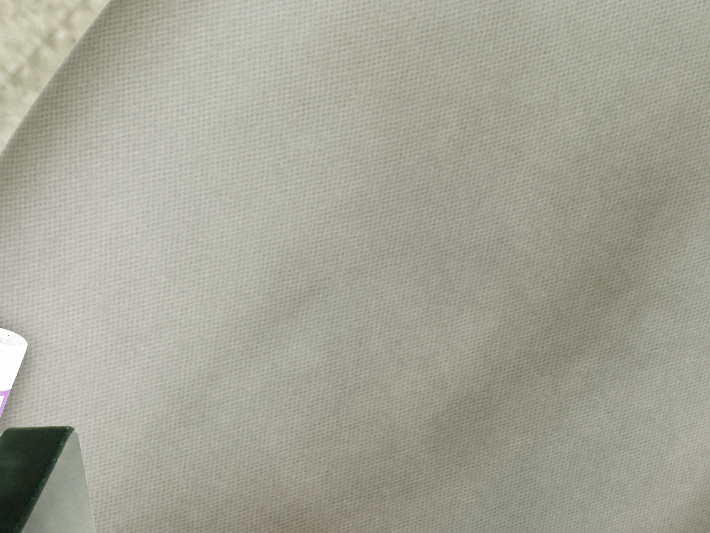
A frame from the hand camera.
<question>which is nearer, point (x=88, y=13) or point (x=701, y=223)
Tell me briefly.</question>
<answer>That's point (x=701, y=223).</answer>
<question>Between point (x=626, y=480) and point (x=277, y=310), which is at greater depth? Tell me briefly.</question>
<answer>Probably point (x=626, y=480).</answer>
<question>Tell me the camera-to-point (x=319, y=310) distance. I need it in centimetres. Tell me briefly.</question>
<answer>I'd say 34.5 cm.</answer>
